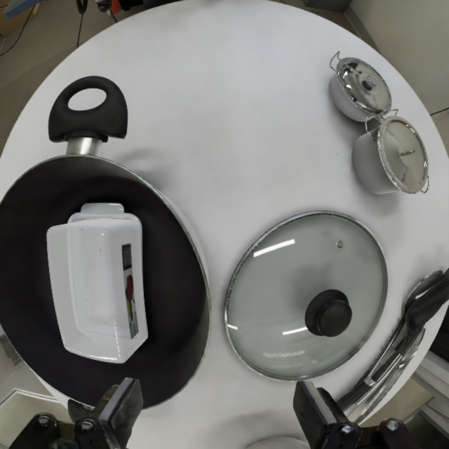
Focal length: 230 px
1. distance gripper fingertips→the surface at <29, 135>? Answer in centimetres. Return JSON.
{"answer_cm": 40.0}
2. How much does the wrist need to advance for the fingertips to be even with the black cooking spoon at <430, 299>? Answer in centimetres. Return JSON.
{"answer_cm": 16.0}
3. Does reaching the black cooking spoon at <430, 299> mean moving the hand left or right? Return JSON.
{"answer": "right"}
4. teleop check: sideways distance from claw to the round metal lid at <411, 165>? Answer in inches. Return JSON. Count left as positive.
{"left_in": -9.1}
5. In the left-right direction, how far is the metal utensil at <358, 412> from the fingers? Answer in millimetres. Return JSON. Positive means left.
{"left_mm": -256}
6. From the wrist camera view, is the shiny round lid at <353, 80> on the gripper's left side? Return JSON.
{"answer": false}
